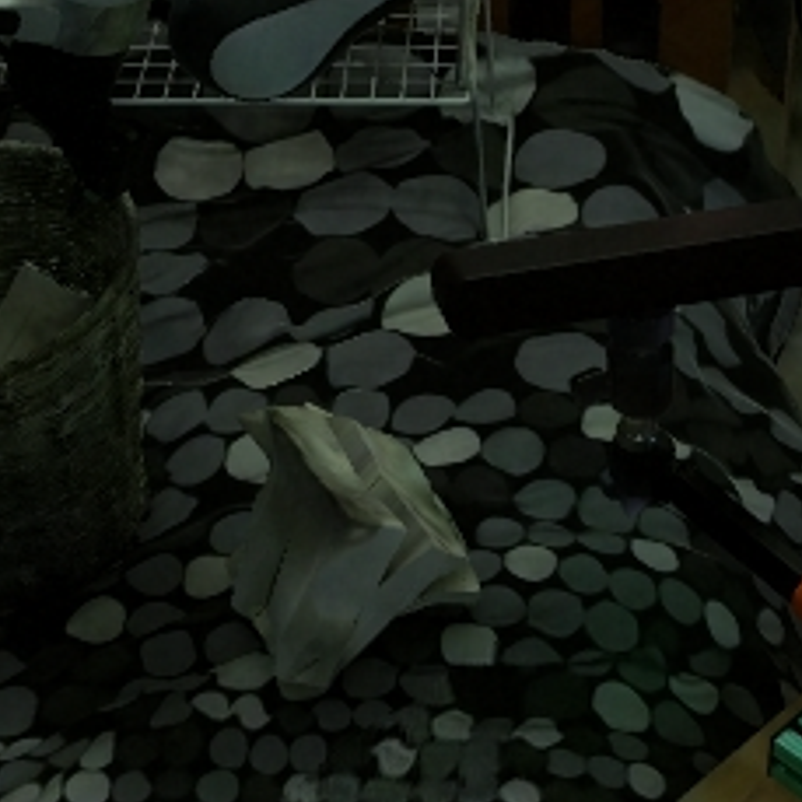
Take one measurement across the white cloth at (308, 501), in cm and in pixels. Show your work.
Physical size ≈ 17.8 cm
Opposite edges: (257, 409), (380, 630)
Apparent size = √((380 − 257)² + (630 − 409)²) = 253 px
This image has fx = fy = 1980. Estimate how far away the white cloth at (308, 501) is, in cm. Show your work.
Distance from the camera = focal length × physical size / apparent size = 1980 × 17.8 / 253 = 139.3 cm
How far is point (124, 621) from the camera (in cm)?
147.8
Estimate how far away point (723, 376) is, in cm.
184.7
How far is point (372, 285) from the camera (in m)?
1.813
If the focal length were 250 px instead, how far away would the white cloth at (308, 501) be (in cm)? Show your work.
Distance from the camera = focal length × physical size / apparent size = 250 × 17.8 / 253 = 17.6 cm
